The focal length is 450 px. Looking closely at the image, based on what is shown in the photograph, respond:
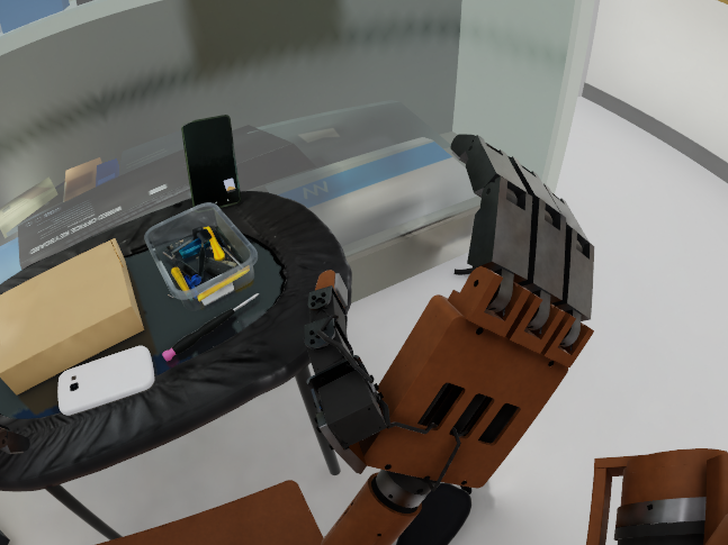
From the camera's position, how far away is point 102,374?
439 mm

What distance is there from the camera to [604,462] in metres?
0.236

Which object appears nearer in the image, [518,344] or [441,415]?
[518,344]

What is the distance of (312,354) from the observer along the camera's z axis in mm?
310

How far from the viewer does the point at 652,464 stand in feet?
0.665

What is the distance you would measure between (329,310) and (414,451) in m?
0.126

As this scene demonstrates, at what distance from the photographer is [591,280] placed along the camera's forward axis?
1.014ft

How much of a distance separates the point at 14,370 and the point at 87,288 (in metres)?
0.144

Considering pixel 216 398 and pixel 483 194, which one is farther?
pixel 216 398

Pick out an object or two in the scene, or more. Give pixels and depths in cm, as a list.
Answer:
- black phone [221, 171]: 67.0 cm
- white back cover [137, 360]: 45.7 cm
- clear plastic tool tray [205, 215]: 63.7 cm
- brown cardboard box [43, 320]: 45.3 cm

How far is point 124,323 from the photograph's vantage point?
1.568 feet

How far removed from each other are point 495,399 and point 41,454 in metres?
0.458

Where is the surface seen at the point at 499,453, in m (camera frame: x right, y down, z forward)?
(0.104, 0.139, 0.314)

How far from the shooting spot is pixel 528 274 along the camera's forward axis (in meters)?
0.281

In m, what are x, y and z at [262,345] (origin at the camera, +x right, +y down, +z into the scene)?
(-0.112, 0.081, 0.484)

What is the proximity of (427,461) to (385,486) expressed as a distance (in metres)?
0.041

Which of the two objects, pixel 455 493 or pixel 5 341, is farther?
pixel 455 493

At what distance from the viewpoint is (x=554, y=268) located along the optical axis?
0.946ft
